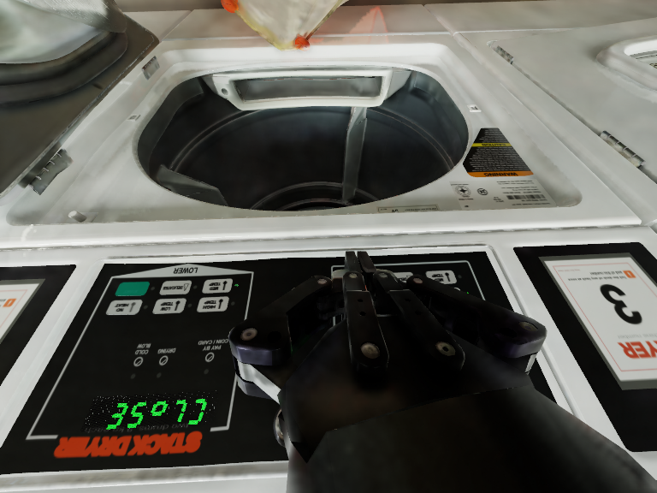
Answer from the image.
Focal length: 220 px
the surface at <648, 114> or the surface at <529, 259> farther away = surface at <648, 114>
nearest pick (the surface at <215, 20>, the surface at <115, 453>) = surface at <115, 453>
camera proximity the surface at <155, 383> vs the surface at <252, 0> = surface at <155, 383>
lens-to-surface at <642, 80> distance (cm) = 33.0
